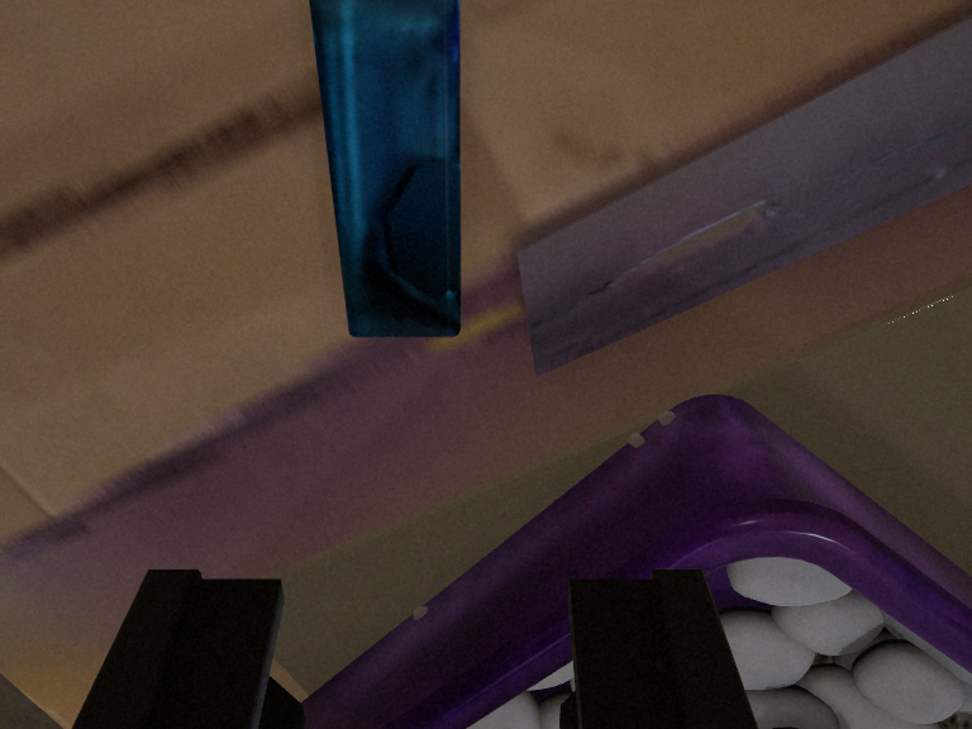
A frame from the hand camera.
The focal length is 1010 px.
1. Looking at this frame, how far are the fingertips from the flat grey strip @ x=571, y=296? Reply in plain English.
Looks like 0.111 metres.
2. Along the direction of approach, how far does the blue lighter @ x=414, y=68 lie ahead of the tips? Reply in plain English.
Around 0.098 metres to go.
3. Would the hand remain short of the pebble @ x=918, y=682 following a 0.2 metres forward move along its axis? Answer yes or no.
No
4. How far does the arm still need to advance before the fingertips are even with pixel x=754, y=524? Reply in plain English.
About 0.056 metres.
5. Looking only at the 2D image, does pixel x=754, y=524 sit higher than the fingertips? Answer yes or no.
Yes.
